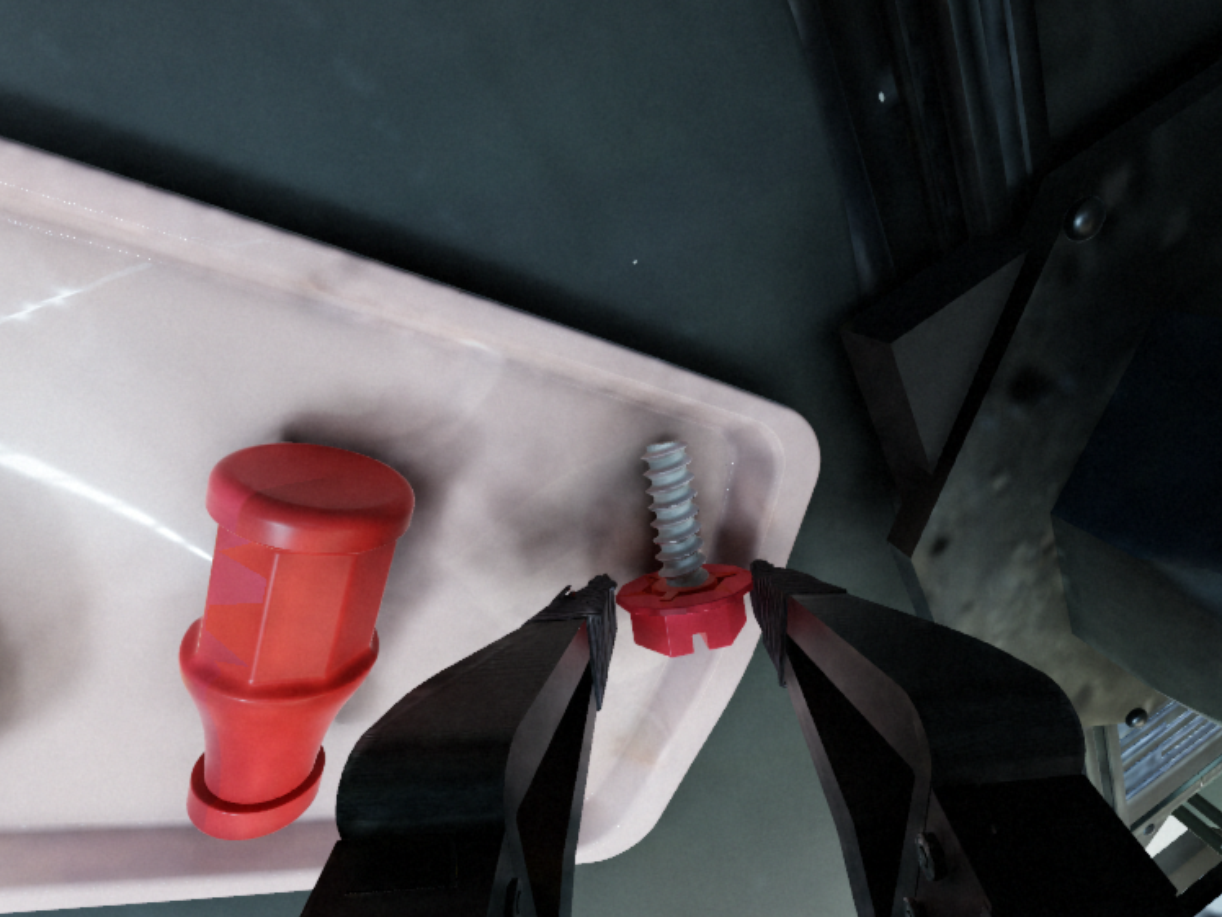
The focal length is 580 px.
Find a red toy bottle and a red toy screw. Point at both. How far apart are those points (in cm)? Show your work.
Red toy bottle: at (270, 659), depth: about 9.9 cm
Red toy screw: at (662, 620), depth: about 12.8 cm
Difference in the image plane: about 6.6 cm
Depth difference = 12.8 - 9.9 = 2.9 cm
Distance = sqrt(difference in the image plane^2 + depth difference^2) = sqrt(6.6^2 + 2.9^2) = 7.2 cm
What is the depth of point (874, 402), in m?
0.139
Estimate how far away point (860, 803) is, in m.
0.098
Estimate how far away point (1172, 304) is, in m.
0.130
